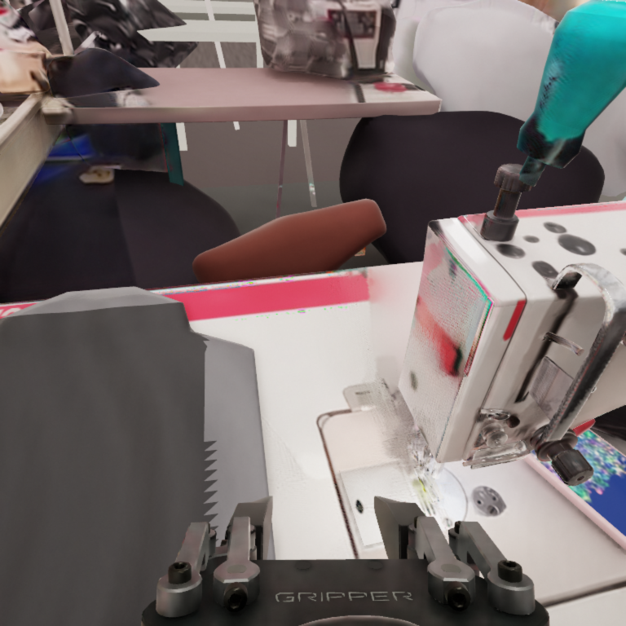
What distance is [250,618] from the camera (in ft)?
0.324

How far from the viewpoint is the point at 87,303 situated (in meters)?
0.526

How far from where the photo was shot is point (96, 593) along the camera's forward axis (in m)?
0.286

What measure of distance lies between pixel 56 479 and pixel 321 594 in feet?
1.045

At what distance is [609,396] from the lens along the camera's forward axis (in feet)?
0.795

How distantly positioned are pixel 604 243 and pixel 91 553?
368 mm

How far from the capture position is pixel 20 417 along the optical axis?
1.290ft

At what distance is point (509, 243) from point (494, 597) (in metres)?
0.164

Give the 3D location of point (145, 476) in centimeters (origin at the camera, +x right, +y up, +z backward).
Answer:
(-13.2, -12.9, -35.2)

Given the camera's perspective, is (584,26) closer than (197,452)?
Yes

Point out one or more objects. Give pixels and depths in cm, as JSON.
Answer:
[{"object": "teal handle", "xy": [586, 44], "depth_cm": 15.5}, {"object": "white sewing machine", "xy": [497, 290], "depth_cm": 19.3}]

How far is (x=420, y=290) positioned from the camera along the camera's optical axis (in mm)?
260

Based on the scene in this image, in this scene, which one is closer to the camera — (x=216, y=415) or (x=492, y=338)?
(x=492, y=338)

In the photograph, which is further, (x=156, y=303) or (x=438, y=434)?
(x=156, y=303)

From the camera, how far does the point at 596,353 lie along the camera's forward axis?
0.571ft

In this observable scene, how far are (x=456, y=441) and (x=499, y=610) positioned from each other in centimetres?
15.5

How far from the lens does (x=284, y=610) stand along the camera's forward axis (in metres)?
0.102

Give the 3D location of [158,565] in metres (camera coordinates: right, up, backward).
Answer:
(-0.104, -0.170, -0.300)
